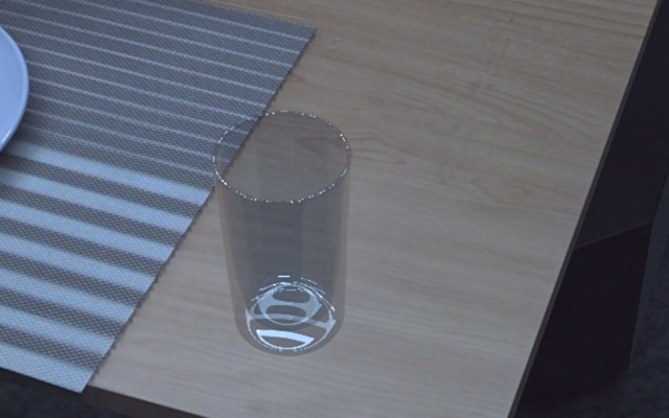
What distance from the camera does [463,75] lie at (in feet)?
3.160

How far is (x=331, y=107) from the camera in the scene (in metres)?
0.945

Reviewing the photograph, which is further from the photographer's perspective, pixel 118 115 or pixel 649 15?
pixel 649 15

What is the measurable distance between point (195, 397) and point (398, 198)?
0.556ft

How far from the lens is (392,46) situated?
0.984 m

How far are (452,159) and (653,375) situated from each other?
89.1 cm

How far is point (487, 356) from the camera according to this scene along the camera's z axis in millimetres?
808

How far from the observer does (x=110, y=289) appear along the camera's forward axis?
0.841 m

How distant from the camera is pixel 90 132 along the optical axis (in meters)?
0.928

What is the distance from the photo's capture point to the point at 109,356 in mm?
812

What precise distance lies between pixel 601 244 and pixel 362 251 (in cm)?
70.4

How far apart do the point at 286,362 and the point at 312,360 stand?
0.012 metres

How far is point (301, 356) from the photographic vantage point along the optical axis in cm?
81.0

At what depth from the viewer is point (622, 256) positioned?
155.3 centimetres

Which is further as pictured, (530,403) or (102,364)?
(530,403)

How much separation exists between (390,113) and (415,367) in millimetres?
189

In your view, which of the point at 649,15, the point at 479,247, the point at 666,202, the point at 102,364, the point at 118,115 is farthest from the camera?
the point at 666,202

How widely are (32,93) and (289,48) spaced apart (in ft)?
0.495

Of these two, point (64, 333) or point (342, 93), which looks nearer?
point (64, 333)

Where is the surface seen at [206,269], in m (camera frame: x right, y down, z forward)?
(-0.066, 0.031, 0.854)

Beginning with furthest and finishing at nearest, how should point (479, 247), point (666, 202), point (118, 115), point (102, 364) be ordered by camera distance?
point (666, 202) → point (118, 115) → point (479, 247) → point (102, 364)

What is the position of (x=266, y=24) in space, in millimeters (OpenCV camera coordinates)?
(-41, -110, 997)

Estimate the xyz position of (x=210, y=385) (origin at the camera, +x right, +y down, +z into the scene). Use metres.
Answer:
(-0.059, 0.084, 0.798)
